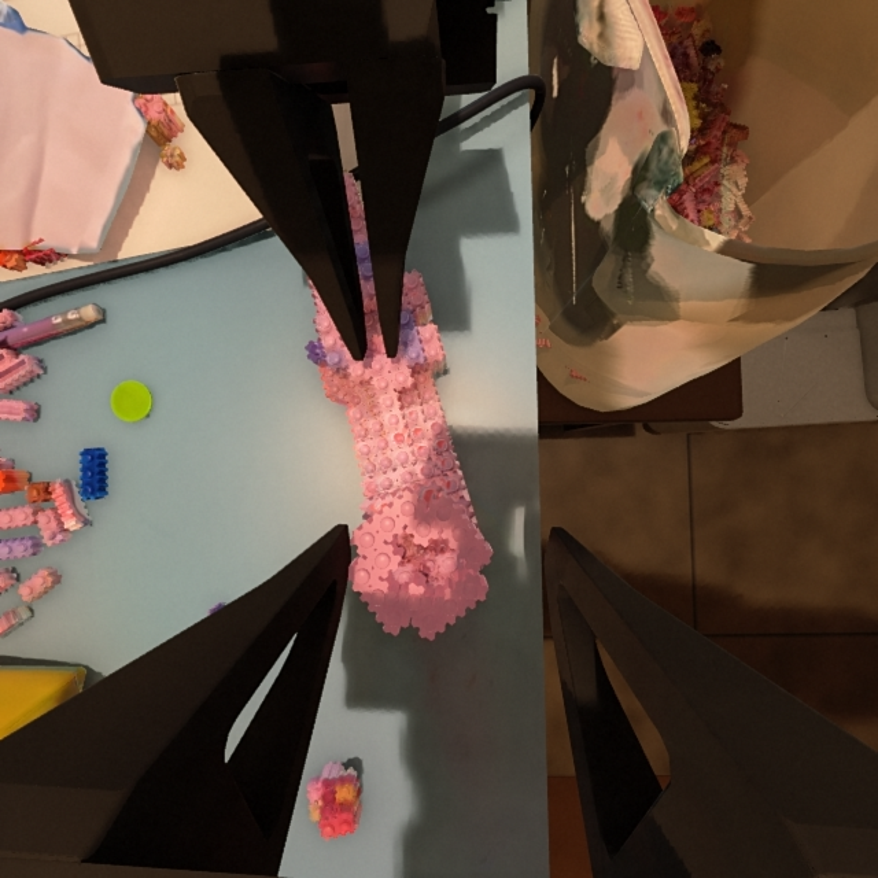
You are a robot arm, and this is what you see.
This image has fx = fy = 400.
Operator: My fingers vs the blue block at (95, 473): how far apart, left to right? In mm, please. Format: JSON Positive means right.
Robot: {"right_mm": -163}
Operator: My fingers vs the yellow-green round disc: how far apart, left to right? In mm, please. Format: JSON Count right as positive.
Robot: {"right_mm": -150}
Operator: My fingers vs the pink block at (10, 517): how far apart, left to right? In mm, please. Format: JSON Positive means right.
Robot: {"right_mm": -200}
Operator: My fingers vs the black cable at (169, 261): how far apart, left to right? In mm, please. Format: JSON Positive means right.
Robot: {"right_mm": -134}
Operator: My fingers vs the spot at pixel (568, 45): how far apart, left to right? In mm, please. Format: JSON Use signs: + is right.
Robot: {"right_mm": 52}
Operator: My fingers vs the spot at pixel (679, 286): how far apart, left to right? In mm, please. Format: JSON Count right as positive.
Robot: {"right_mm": 111}
Operator: In the gripper's own coordinates, how far up or down is the yellow-green round disc from its approach axis? In mm, please. Format: JSON Positive means up.
Robot: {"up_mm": 6}
Operator: Determine the lateral and vertical displacement of the end effector required to align it with the spot at pixel (611, 329) in the tool frame. In mm, please. Format: JSON Positive means right and up.
Robot: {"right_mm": 99, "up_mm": 14}
